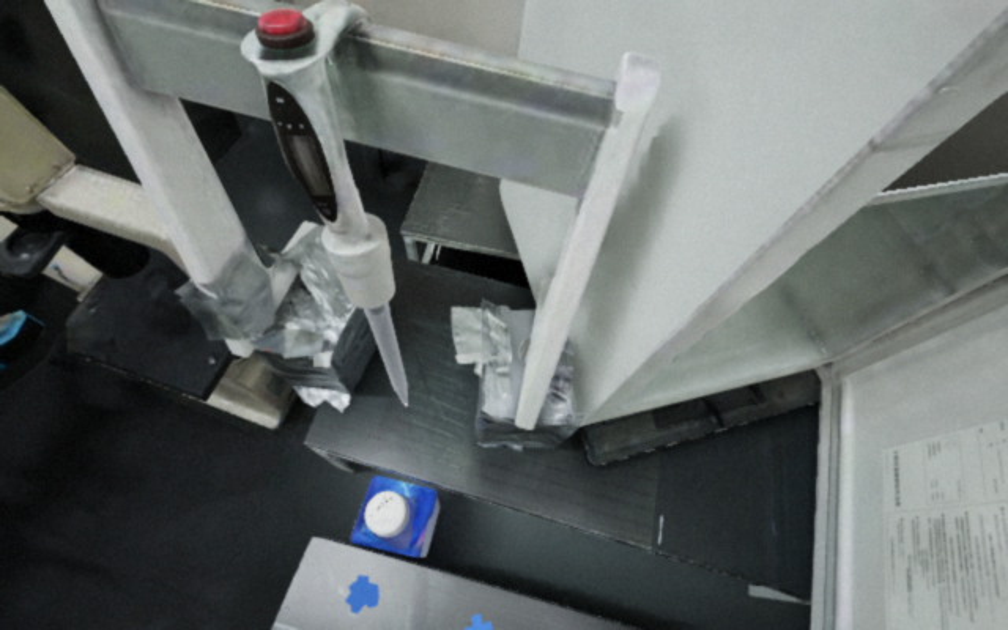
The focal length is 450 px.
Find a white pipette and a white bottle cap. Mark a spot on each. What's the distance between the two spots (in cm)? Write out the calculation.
White pipette: at (293, 82), depth: about 18.7 cm
White bottle cap: at (385, 523), depth: about 41.9 cm
Difference in the image plane: about 29.4 cm
Depth difference = 41.9 - 18.7 = 23.2 cm
Straight-line distance = sqrt(difference in the image plane^2 + depth difference^2) = sqrt(29.4^2 + 23.2^2) = 37.5 cm
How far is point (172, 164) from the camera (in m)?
0.278
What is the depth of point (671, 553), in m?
0.460
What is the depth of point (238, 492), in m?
0.588
